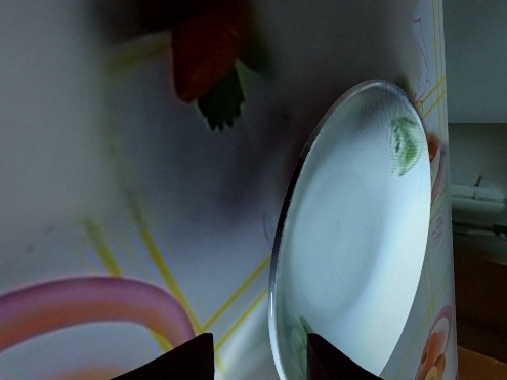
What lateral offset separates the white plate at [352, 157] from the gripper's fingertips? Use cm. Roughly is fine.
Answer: 4 centimetres right
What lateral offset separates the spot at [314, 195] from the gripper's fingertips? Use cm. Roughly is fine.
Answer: 2 centimetres right
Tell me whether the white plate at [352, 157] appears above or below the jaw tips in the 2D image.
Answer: above
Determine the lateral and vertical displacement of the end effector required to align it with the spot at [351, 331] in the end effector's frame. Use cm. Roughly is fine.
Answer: 5 centimetres right; 6 centimetres down
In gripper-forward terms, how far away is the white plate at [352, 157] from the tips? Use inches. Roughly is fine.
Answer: approx. 4 inches
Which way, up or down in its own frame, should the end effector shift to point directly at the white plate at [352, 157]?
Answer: up
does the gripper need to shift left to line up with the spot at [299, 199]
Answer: no
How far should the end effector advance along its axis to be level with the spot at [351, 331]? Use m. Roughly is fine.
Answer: approx. 0.10 metres
